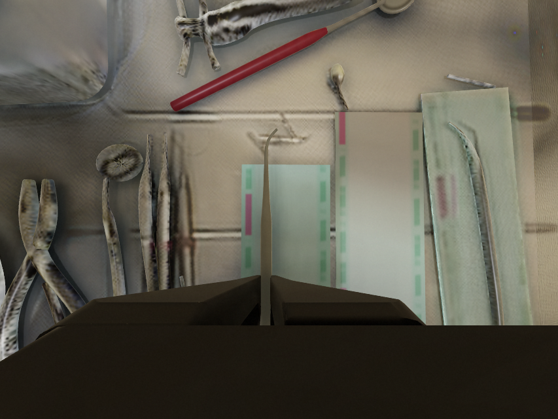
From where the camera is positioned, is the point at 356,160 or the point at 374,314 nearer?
the point at 374,314

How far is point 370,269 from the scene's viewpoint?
122 mm

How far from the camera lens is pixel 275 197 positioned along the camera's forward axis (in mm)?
123

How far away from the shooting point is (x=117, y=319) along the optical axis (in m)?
0.027

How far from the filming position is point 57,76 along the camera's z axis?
9.8 centimetres

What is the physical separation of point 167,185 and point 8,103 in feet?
0.312

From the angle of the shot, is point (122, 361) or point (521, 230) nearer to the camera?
point (122, 361)

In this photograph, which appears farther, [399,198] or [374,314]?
[399,198]

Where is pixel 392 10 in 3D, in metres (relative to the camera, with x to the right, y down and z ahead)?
(0.064, -0.112, 0.124)

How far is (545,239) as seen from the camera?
0.420 ft

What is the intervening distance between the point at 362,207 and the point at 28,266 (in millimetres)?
182

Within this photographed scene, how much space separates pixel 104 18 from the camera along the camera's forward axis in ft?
0.387

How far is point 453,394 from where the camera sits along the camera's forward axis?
20mm

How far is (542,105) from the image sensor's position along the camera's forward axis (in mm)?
131

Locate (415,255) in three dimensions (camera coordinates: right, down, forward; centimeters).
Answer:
(7.6, 2.5, 12.3)

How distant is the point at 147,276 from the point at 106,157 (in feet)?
0.208

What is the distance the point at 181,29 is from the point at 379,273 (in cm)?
16.8

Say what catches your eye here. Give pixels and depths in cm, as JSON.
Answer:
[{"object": "flat paper pouch", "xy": [386, 249], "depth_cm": 12.3}, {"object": "beige dental probe", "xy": [265, 311], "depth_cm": 9.9}, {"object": "pale green pouch", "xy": [453, 165], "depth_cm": 12.4}, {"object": "metal dental syringe", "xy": [227, 18], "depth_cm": 11.2}, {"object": "steel dental pliers", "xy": [34, 241], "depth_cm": 11.4}]
